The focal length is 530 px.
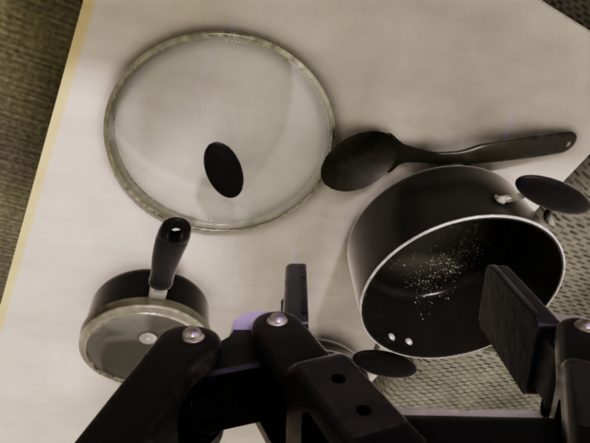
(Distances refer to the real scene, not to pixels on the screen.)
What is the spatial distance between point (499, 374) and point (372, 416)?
3.208 feet

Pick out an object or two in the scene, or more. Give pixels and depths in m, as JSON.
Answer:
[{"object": "clear glass lid", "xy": [193, 145], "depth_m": 0.500}, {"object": "big pot", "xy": [433, 213], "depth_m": 0.521}, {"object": "black serving spoon", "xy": [385, 155], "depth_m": 0.568}, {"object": "small black saucepan", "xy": [182, 296], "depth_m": 0.611}]

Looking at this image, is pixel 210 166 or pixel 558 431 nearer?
pixel 558 431

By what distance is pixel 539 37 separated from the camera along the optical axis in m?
0.504

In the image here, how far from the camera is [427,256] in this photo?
2.210ft

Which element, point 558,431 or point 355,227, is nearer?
point 558,431

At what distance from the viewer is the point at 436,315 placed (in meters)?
0.691

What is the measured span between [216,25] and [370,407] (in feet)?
1.427

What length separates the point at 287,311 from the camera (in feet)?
0.437

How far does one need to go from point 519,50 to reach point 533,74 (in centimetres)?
3.4

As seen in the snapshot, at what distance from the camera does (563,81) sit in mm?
538

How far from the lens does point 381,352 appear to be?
645 mm

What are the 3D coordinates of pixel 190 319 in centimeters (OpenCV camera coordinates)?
(-11.9, 11.1, 59.7)

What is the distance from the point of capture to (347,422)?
8.3cm

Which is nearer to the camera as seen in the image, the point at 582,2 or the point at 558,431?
the point at 558,431

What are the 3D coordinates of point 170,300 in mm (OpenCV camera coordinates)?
(-141, 89, 592)

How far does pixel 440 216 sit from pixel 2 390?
664 millimetres

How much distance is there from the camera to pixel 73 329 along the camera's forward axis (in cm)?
69.4
